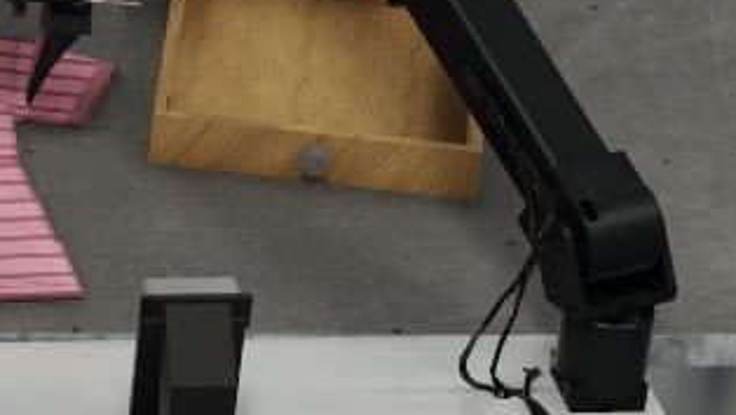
Q: Using depth, how far is the spot at <549, 106> from the spot at <329, 268>?
A: About 0.22 m
Q: Q: distance between the spot at <699, 373> and the spot at <434, 308>?
A: About 0.99 m
Q: Quick one: depth of the spot at <104, 277>?
A: About 3.58 m
Q: What's the depth of the spot at <249, 240> in this frame?
A: About 3.65 m
Q: What's the distance to the spot at <549, 106> from the camera position?
A: About 3.49 m
Q: How much farther from the camera is the spot at <699, 373> than the spot at <434, 308>?
A: About 0.96 m
Q: depth of the spot at <430, 165>
A: About 3.72 m
Q: Estimate how far from the lens the spot at <329, 268> is.
A: About 3.63 m
